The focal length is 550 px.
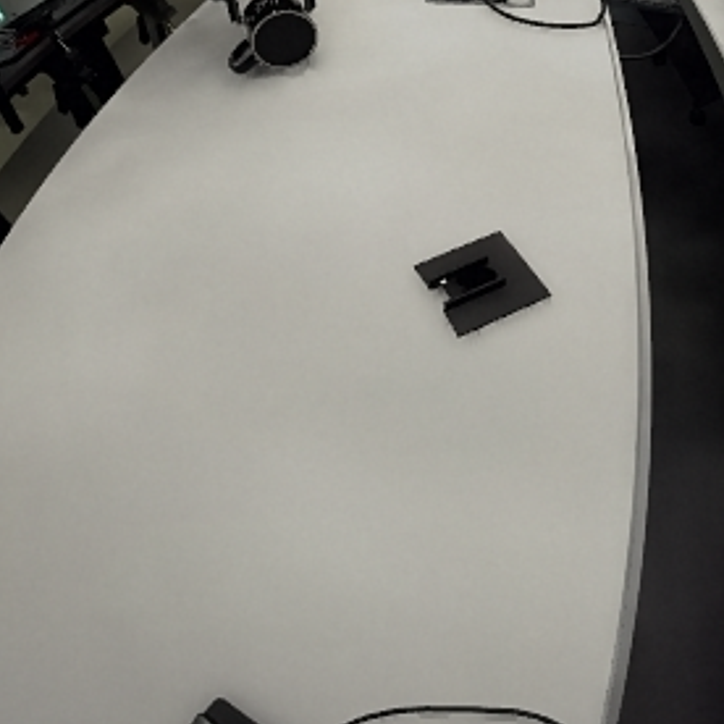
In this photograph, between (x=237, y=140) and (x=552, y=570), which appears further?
(x=237, y=140)

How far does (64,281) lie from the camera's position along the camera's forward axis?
0.499m

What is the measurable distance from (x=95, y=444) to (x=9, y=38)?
72.9 cm

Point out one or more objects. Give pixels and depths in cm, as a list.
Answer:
- black mug (276,45): 60.7 cm

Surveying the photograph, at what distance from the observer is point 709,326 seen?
116.9 cm

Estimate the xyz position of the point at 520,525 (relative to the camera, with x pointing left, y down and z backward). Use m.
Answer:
(-0.094, 0.095, -0.306)

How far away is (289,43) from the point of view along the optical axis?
0.608 metres

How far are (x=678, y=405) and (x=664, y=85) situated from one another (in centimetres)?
141.6

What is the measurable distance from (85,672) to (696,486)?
1119 mm

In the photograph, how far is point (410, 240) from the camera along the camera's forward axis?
43.8 centimetres

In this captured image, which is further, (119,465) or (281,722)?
(119,465)

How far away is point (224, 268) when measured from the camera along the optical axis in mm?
457

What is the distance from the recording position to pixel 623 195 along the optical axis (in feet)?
1.427

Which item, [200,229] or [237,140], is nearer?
[200,229]

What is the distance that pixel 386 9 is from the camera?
0.702m

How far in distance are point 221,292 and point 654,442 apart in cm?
97.1

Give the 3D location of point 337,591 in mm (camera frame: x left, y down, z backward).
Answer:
(15, 134, -303)

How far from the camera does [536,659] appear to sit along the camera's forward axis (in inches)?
10.37
